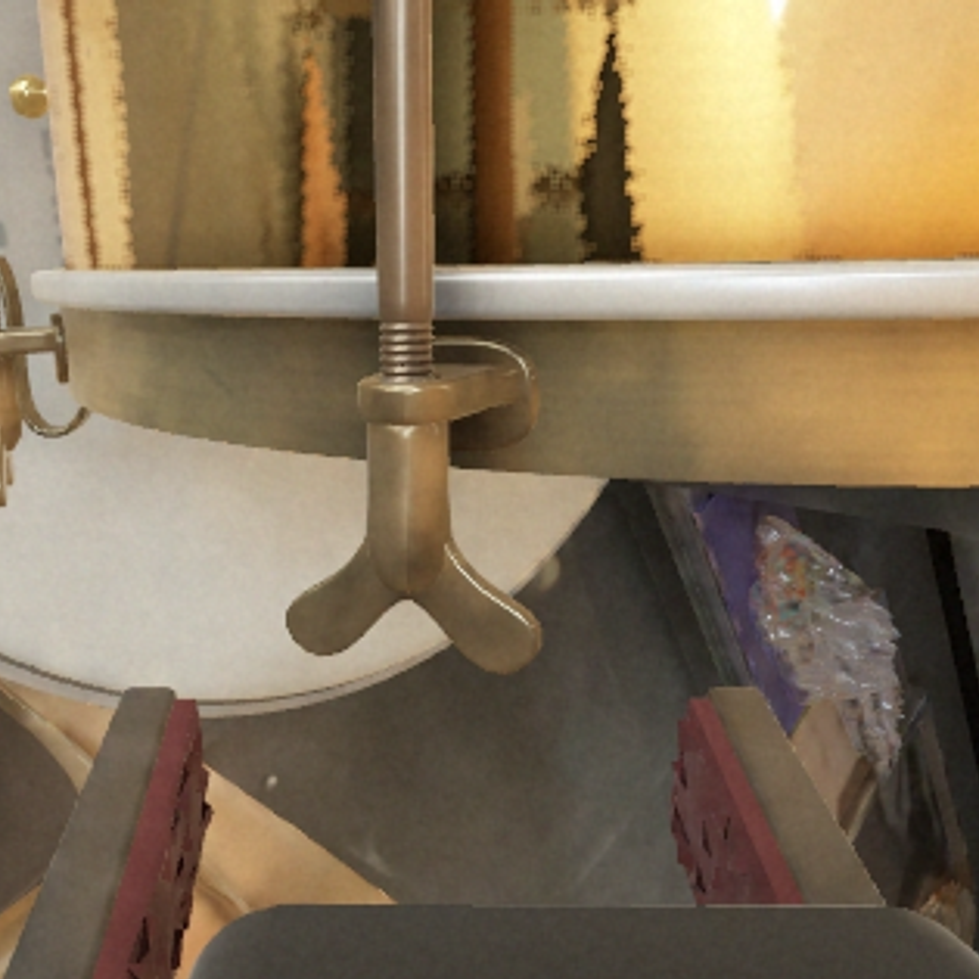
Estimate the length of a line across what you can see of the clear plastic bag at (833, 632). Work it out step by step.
Physical size ≈ 15.8 cm
Endpoints: (783, 683), (870, 596)
Size in pixels = √((870 − 783)² + (683 − 596)²) = 123 px
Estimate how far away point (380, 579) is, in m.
0.129
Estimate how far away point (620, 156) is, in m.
0.128
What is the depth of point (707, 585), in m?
1.201
